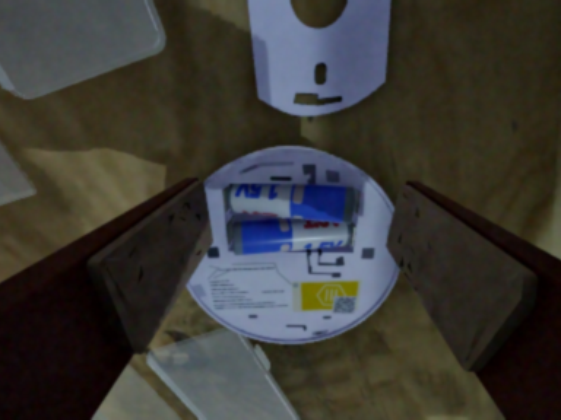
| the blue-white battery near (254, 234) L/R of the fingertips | Left |
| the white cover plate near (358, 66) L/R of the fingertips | Right |
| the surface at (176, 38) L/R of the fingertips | Left |
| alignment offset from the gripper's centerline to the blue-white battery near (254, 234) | 16 millimetres left / 12 millimetres down |
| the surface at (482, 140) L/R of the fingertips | Right |
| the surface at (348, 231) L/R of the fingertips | Right |
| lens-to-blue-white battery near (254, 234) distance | 82 millimetres |
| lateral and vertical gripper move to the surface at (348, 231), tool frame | 21 millimetres right / 15 millimetres down |
